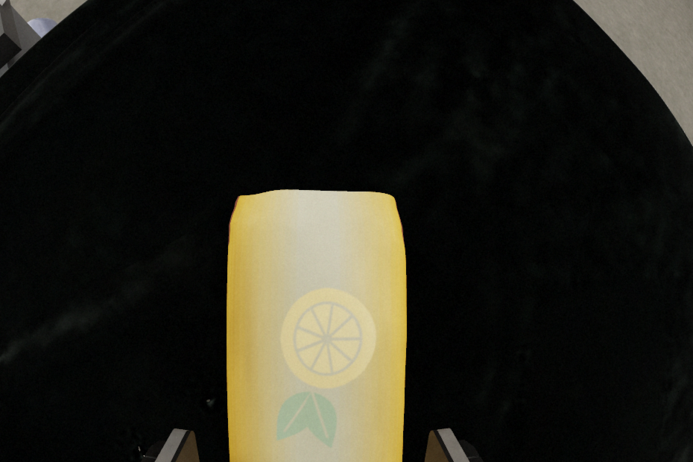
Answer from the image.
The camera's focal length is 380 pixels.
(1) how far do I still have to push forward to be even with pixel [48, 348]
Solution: 3.6 centimetres
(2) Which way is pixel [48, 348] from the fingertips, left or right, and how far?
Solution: 13.8 centimetres to the left
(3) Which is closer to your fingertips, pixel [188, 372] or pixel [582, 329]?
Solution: Pixel [188, 372]
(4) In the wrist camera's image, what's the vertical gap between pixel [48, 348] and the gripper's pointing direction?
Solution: 1.4 centimetres up
